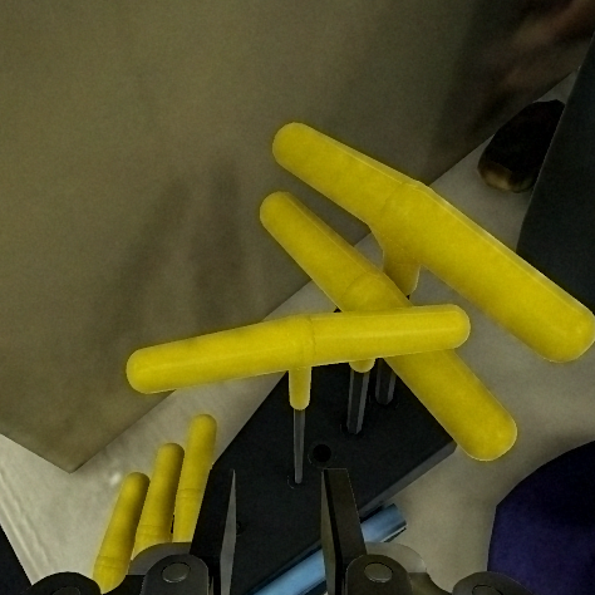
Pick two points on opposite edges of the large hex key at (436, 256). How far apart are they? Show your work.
True size ≈ 12.6 cm
Endpoints: (276, 134), (572, 360)
Size in the image = √((572 − 276)² + (360 − 134)²) = 372 px
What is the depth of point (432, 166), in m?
0.425
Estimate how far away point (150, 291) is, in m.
0.273
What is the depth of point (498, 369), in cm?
34.7
